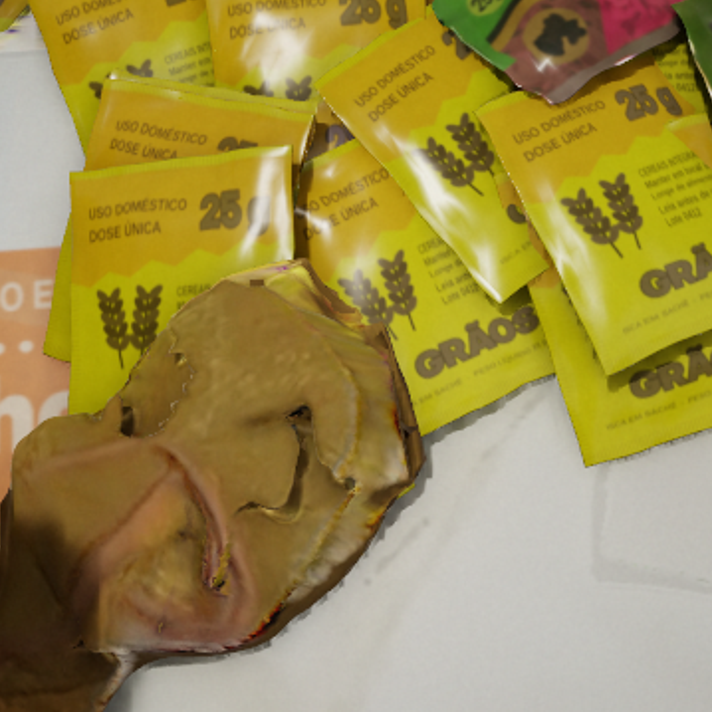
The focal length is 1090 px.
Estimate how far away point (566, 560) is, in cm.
36.9
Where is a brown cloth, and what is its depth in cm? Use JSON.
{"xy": [185, 514], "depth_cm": 34.2}
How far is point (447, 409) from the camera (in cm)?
37.1
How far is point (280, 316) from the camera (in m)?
0.344
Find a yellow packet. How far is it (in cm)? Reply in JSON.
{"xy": [617, 266], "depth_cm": 36.0}
